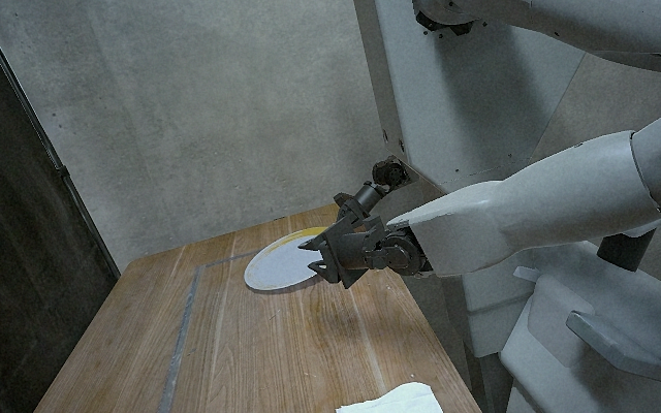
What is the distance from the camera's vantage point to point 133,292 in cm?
130.9

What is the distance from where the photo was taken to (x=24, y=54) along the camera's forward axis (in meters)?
1.36

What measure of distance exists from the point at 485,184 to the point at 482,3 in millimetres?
251

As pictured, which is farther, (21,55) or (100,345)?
(21,55)

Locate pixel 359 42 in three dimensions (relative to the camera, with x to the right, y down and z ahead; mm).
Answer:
(88, -488, 1462)

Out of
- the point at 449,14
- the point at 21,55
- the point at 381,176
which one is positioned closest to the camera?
the point at 449,14

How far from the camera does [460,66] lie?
85.7cm

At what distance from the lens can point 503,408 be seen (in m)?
1.14

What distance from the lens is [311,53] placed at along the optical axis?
1.45 metres

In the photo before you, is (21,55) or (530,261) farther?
(21,55)

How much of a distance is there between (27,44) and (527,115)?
1315 mm

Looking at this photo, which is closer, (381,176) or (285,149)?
(381,176)

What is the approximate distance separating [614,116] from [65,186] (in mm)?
1714

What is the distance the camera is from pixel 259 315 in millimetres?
1026

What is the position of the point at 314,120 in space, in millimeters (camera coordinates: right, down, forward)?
(-49, -266, 1509)

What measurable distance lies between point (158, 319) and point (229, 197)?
514mm

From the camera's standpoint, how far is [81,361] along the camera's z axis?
3.383 ft

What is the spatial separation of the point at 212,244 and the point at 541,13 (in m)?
1.17

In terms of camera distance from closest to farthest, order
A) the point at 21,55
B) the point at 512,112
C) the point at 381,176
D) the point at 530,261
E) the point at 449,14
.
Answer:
1. the point at 449,14
2. the point at 512,112
3. the point at 530,261
4. the point at 381,176
5. the point at 21,55

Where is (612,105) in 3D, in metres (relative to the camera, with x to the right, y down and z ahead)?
(0.930, -0.332, 1.614)

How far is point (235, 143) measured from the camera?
1.50 metres

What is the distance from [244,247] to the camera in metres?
1.42

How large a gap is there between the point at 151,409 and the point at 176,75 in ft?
3.12
